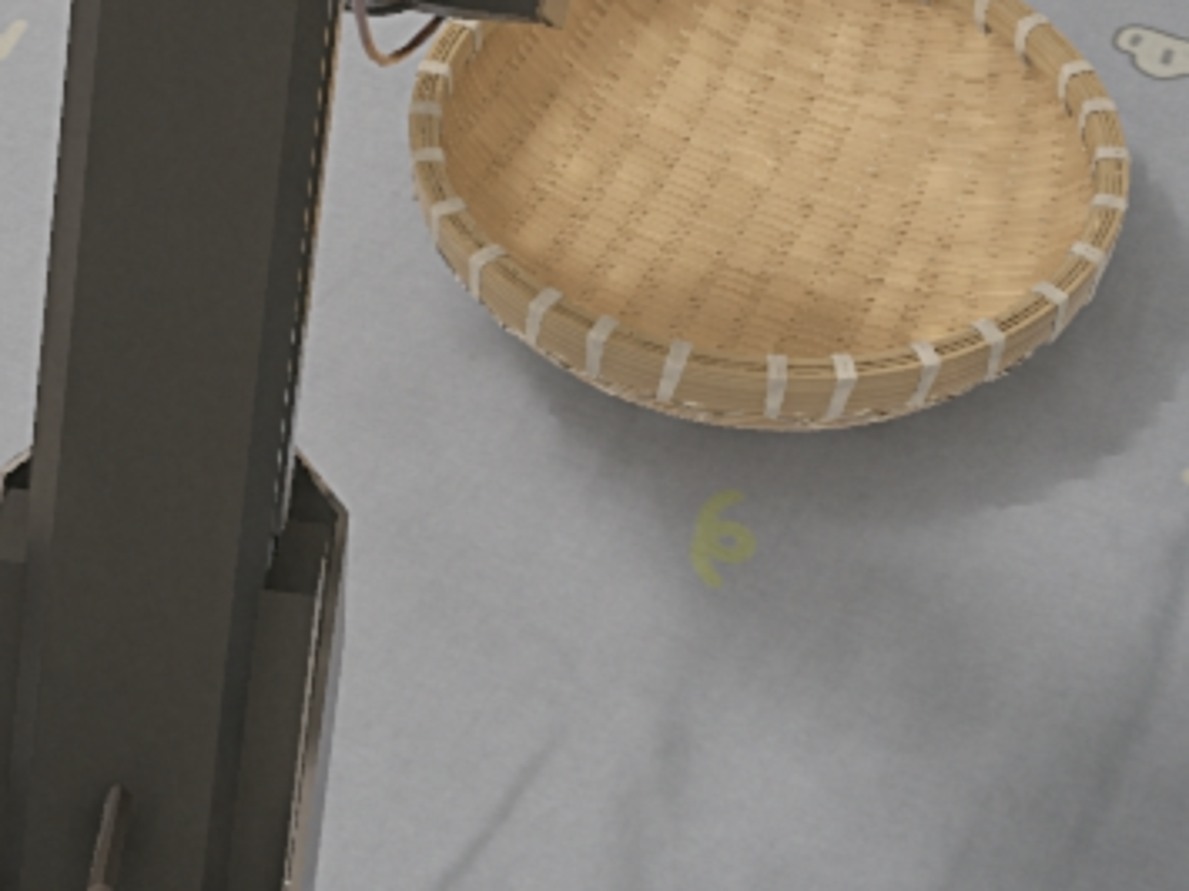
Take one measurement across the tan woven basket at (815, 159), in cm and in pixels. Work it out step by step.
True size ~ 27.4 cm
Edges: (412, 150), (1128, 195)
Size in the image = sqrt((1128 - 412)**2 + (195 - 150)**2) = 717 px
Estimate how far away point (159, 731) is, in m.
0.504
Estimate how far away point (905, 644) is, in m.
0.848
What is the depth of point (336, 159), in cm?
106.3
